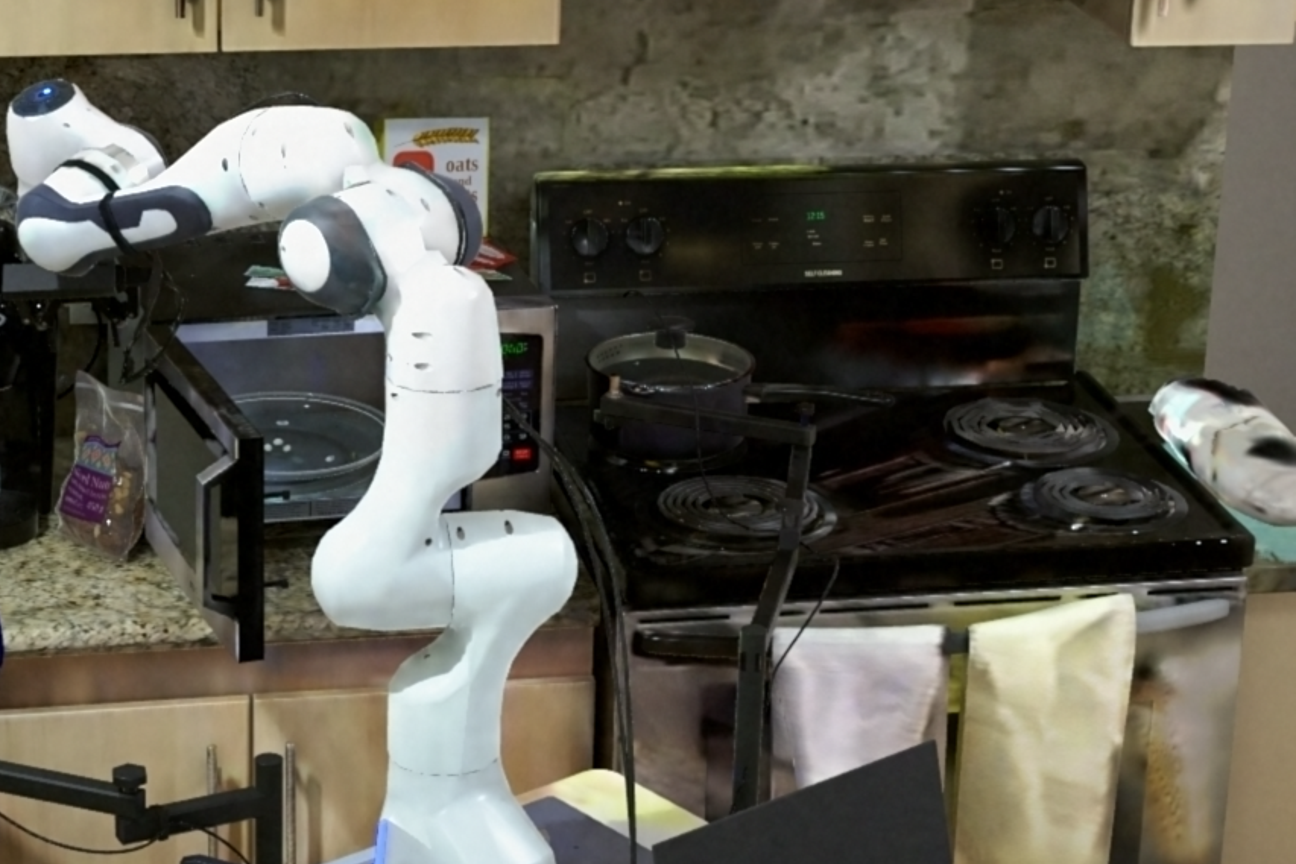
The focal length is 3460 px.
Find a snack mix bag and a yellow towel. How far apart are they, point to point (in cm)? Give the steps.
Snack mix bag: pixel (110, 482), depth ≈ 401.9 cm
Yellow towel: pixel (1033, 685), depth ≈ 393.4 cm
Gap in the image plane ≈ 108.4 cm
Depth gap = 401.9 - 393.4 = 8.5 cm
Total distance = √(gap in the image plane² + depth gap²) = √(108.4² + 8.5²) = 108.7 cm
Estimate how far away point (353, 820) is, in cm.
402.6
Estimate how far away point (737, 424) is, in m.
3.858
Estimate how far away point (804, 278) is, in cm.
441.0
